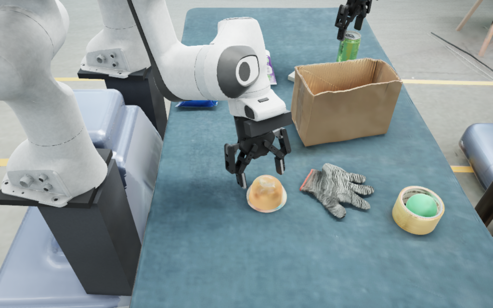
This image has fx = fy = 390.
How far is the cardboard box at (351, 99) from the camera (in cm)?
95.4
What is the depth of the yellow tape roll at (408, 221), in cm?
85.5
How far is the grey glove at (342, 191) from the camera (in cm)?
86.9
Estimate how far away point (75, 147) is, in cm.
78.8
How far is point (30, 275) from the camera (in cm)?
119.4
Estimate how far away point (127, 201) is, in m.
1.061
